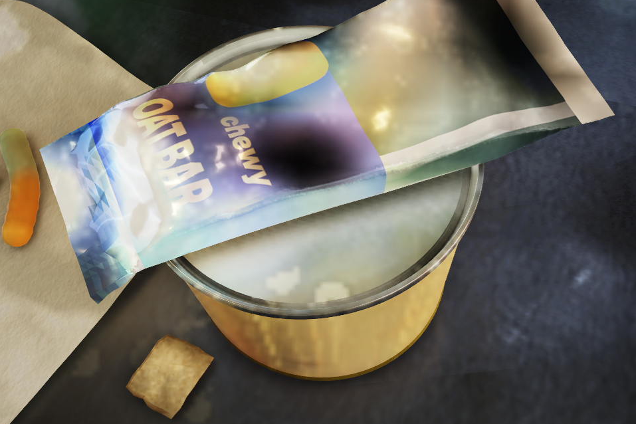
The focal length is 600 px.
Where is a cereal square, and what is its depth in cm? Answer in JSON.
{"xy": [165, 391], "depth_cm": 18.1}
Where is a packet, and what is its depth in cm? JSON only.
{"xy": [145, 175], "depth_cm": 13.0}
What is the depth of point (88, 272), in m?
0.134
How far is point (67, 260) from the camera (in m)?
0.207
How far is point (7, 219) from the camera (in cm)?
21.1
